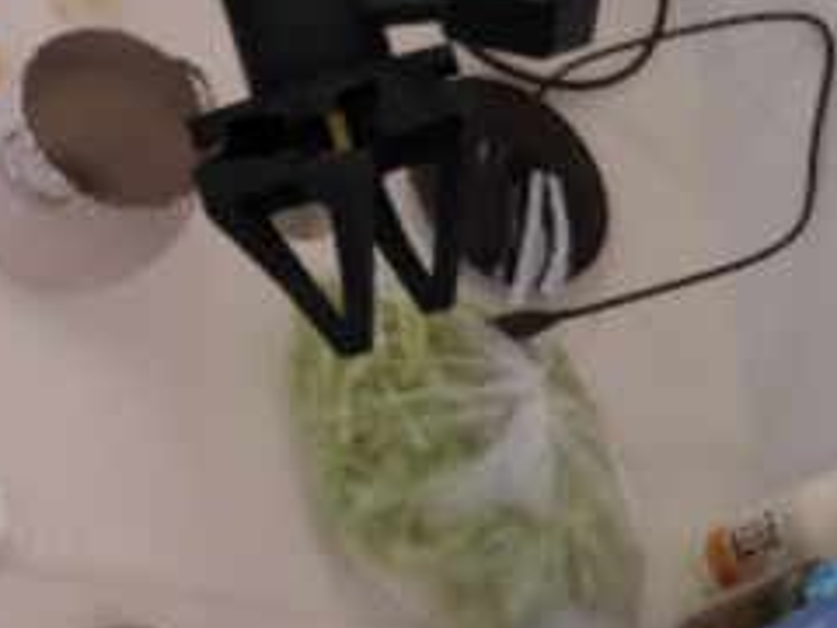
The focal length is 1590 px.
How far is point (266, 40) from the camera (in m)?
0.58
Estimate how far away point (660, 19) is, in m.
1.21
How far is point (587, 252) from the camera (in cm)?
105.0
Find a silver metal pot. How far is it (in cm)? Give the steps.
Pixel: (81, 99)
Edges: (22, 288), (146, 42)
Size in the image = sqrt((146 - 22)**2 + (288 - 42)**2) = 275 px
Real size ~ 14.4 cm
Depth = focal length * real size / size in the image = 1590 * 14.4 / 275 = 83.3 cm
